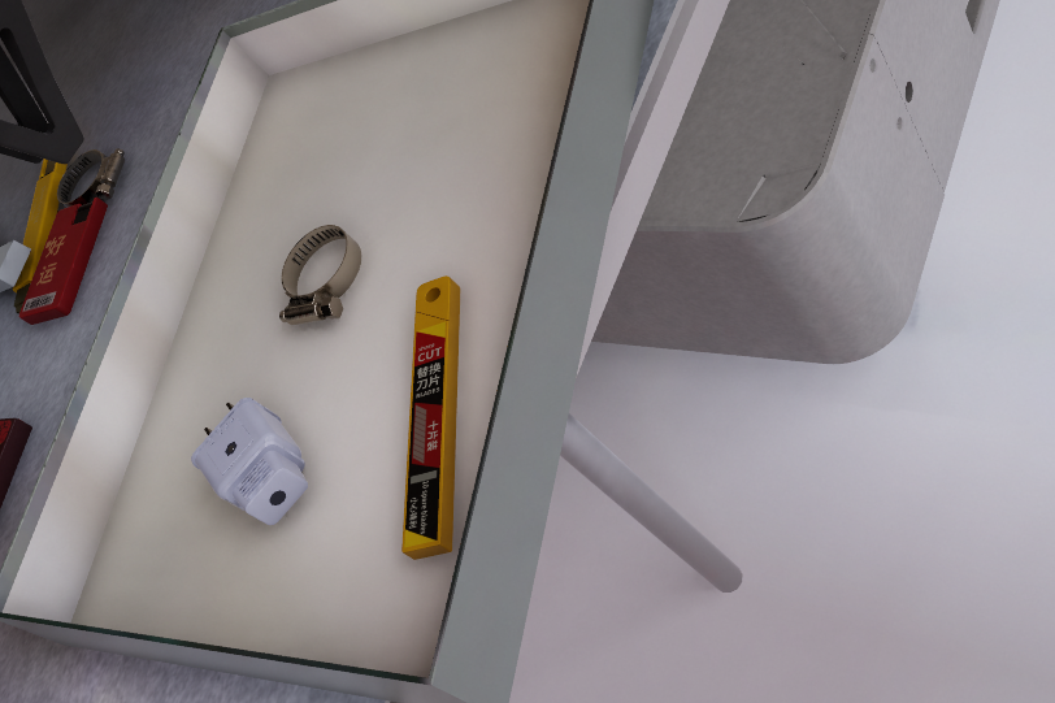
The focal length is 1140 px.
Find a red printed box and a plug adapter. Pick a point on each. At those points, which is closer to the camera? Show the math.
Red printed box: pixel (68, 248), depth ~ 59.5 cm
Plug adapter: pixel (260, 451), depth ~ 40.3 cm
Comparison: 40.3 < 59.5
Closer to the camera: plug adapter
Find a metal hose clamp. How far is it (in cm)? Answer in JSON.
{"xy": [103, 183], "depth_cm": 60.5}
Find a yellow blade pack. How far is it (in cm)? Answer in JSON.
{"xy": [428, 495], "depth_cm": 36.8}
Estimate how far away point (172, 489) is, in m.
0.46
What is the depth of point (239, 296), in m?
0.50
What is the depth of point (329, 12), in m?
0.52
